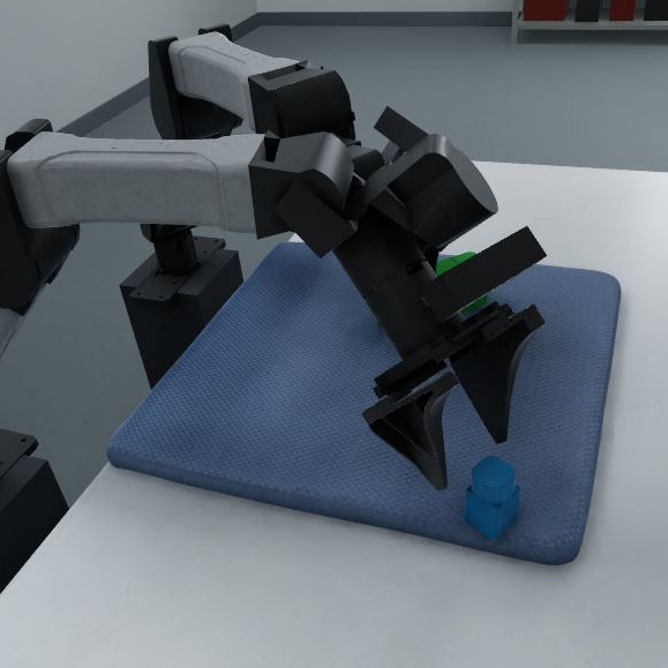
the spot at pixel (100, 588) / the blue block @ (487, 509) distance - 33 centimetres
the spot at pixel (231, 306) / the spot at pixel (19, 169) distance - 40 centimetres
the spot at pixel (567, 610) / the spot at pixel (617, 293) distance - 44 centimetres
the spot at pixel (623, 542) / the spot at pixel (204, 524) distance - 36 centimetres
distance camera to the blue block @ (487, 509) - 58 centimetres
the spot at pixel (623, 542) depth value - 61 centimetres
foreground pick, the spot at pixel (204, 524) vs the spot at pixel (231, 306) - the spot at pixel (204, 524)
